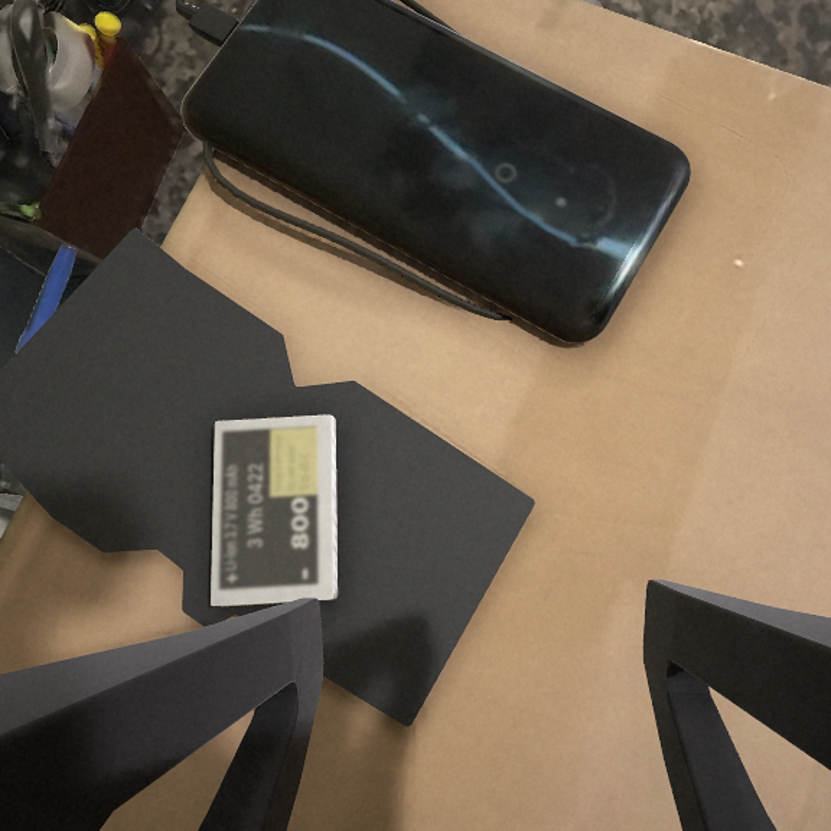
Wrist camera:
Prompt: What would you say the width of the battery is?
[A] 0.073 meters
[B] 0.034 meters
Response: [B]

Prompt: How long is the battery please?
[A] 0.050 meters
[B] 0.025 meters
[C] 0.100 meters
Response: [A]

